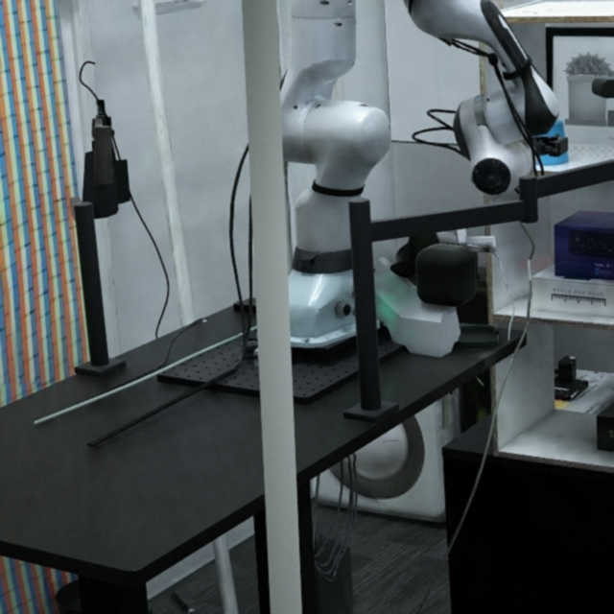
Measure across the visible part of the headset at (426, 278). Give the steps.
Physical span ≈ 22.1 cm
Opposite edges: (399, 343), (446, 232)
Span in pixels = √((446 - 399)² + (343 - 232)²) = 121 px
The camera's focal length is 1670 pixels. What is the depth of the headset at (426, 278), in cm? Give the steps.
Depth = focal length × physical span / span in pixels = 1670 × 22.1 / 121 = 305.0 cm
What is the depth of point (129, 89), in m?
4.018
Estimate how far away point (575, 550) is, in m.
3.448
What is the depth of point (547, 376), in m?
3.664
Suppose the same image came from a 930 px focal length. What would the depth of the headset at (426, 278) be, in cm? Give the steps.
Depth = focal length × physical span / span in pixels = 930 × 22.1 / 121 = 169.9 cm
